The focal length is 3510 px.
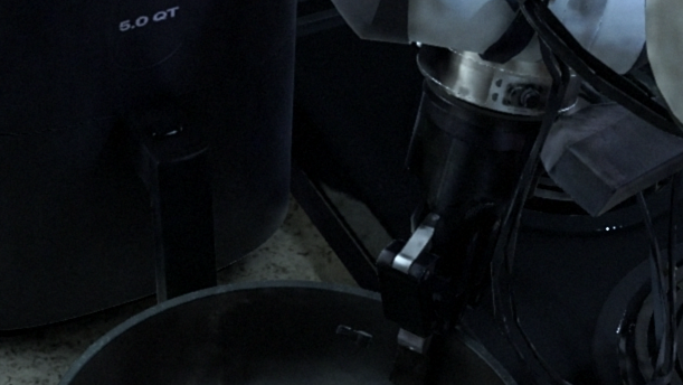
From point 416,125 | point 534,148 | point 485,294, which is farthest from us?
point 485,294

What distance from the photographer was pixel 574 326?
6.631 feet

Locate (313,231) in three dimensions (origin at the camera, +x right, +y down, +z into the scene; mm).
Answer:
(-17, 24, 2141)

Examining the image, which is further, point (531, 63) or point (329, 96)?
point (329, 96)

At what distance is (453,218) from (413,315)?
0.189 ft

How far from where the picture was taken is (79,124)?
195.8cm

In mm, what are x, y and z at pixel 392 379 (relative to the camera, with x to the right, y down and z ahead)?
(28, 103, 1924)

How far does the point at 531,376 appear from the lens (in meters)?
1.783

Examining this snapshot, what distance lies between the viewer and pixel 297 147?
214.6 centimetres

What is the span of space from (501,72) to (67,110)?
270mm

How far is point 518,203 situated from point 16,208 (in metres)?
0.372

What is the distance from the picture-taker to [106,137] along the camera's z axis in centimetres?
197.3

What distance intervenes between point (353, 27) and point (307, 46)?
47.2 cm

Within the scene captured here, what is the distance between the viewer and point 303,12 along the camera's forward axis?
2197 mm

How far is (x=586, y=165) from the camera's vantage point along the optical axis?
1.783 meters

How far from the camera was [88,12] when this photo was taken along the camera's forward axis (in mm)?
1909

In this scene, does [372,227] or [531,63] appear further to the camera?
[372,227]
